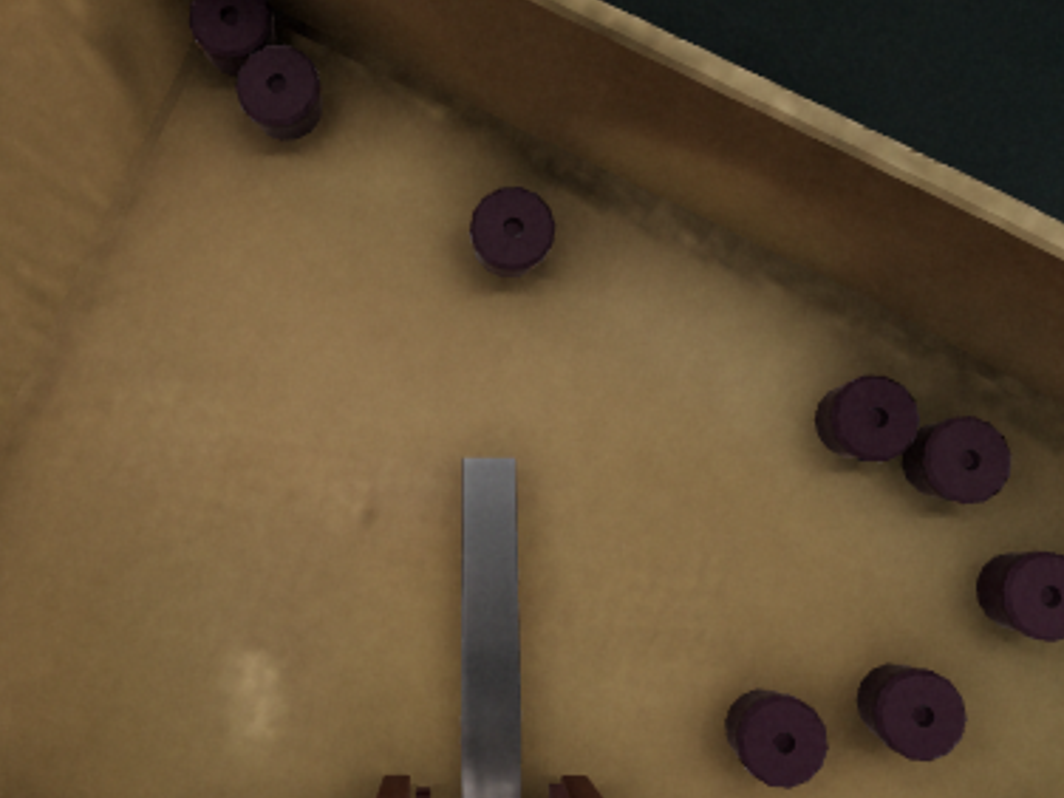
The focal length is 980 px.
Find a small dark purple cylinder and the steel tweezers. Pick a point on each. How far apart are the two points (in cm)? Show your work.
Small dark purple cylinder: pixel (929, 731), depth ≈ 14.1 cm
Steel tweezers: pixel (493, 703), depth ≈ 14.8 cm
Difference in the image plane ≈ 6.2 cm
Depth difference = 14.8 − 14.1 = 0.7 cm
Straight-line distance = √(difference in the image plane² + depth difference²) = √(6.2² + 0.7²) = 6.2 cm
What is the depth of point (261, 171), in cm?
16.0
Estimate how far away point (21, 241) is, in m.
0.150
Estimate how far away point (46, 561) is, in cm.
15.4
